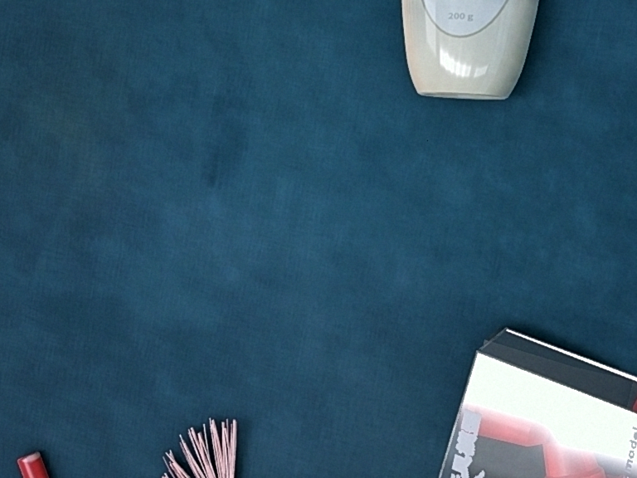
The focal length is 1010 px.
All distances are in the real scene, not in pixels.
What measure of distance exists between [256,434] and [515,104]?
24.3 centimetres

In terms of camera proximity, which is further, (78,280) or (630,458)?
(78,280)

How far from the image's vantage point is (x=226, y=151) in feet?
1.96

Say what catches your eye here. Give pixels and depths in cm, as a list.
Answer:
- red candle [28,463]: 64.6 cm
- bookmark [233,436]: 59.4 cm

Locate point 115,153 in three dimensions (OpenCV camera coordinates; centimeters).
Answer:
(-12.5, -5.2, 62.4)

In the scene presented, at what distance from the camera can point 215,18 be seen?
595mm

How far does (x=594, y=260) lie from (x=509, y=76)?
0.349 feet

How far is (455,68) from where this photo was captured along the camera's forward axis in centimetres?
49.6

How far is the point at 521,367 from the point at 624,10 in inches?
7.50

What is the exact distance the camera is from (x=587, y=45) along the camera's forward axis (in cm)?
52.1

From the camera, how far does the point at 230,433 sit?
609mm

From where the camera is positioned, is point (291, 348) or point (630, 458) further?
point (291, 348)

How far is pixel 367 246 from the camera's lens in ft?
1.87

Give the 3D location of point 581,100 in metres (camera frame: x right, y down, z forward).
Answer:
(0.136, -0.071, 0.524)

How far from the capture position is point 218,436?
0.61 meters

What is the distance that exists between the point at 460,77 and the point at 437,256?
4.20 inches

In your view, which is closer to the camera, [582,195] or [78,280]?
[582,195]

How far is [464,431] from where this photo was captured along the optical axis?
0.48 m
